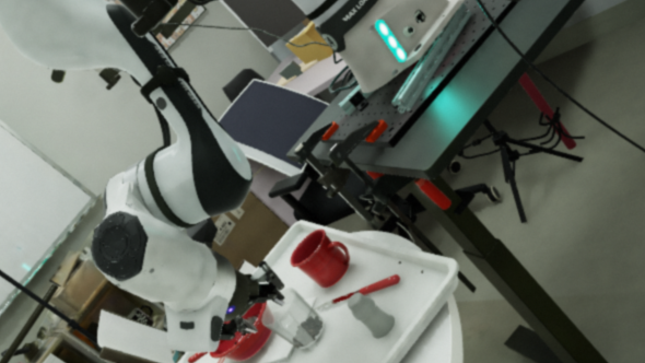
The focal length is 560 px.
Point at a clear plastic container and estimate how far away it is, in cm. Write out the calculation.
Location: (303, 335)
Opposite edges: (279, 336), (310, 305)
Size in the image = √((310 - 279)² + (336 - 305)²) = 44 px
Physical size ≈ 7.4 cm
Depth = focal length · physical size / size in the image = 560 · 7.4 / 44 = 94.2 cm
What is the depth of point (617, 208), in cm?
171.0
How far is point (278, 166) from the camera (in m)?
2.148
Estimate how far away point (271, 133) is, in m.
2.238
